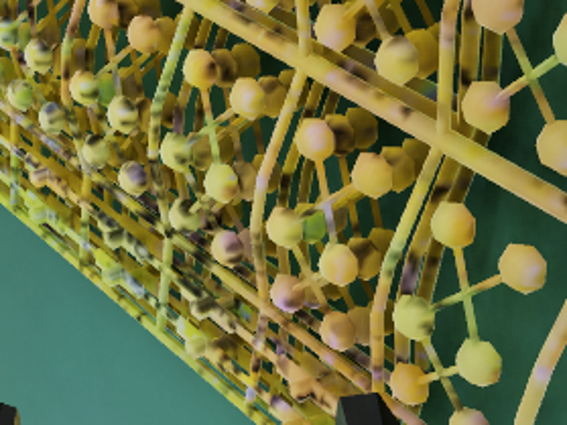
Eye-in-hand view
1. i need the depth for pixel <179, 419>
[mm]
From where the picture was taken, pixel <179, 419> is about 353 mm away.
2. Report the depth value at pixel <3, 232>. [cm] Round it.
Seen from the camera, pixel <3, 232> lies at a depth of 40 cm.
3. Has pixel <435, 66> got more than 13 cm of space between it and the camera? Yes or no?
Yes.
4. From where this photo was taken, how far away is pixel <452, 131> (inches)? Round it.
Pixel <452, 131> lies at roughly 9 in from the camera.
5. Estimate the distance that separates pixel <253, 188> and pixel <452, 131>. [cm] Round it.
The distance separating pixel <253, 188> and pixel <452, 131> is roughly 6 cm.
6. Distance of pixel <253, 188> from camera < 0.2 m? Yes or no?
No.
